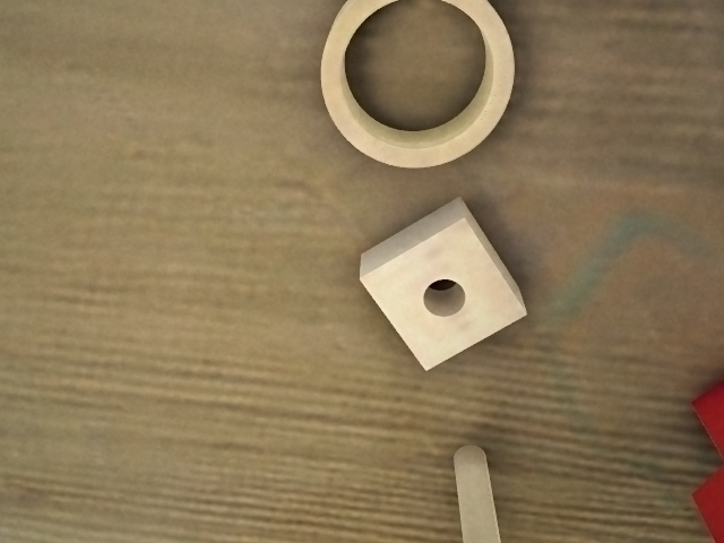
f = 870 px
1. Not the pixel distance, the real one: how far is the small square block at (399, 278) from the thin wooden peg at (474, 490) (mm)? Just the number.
60
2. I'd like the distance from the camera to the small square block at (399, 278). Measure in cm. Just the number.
20.1
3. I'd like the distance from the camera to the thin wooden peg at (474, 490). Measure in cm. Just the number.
22.0
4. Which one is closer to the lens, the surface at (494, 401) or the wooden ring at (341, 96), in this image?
wooden ring at (341, 96)
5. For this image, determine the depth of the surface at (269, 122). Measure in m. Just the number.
0.201
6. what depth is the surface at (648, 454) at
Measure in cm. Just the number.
23.8
